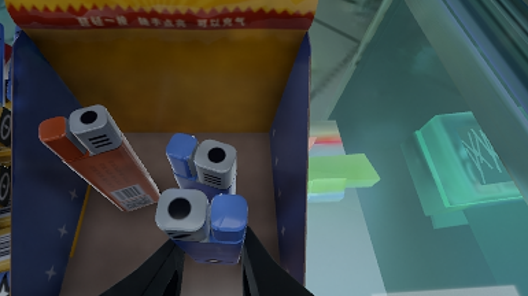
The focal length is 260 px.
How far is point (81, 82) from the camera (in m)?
0.148
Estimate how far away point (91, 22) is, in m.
0.113
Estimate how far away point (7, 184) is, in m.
0.158
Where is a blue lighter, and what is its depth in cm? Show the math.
Location: (216, 219)
Edges: (156, 221), (245, 232)
Span in pixels = sqrt((245 - 156)^2 + (232 - 221)^2) = 90 px
Physical span ≈ 2.4 cm
Distance = focal length * physical span / span in pixels = 260 * 2.4 / 90 = 6.9 cm
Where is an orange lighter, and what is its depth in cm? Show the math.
Location: (102, 162)
Edges: (79, 175), (128, 142)
Span in pixels = sqrt((128 - 79)^2 + (175 - 142)^2) = 59 px
Physical span ≈ 2.5 cm
Distance = focal length * physical span / span in pixels = 260 * 2.5 / 59 = 11.0 cm
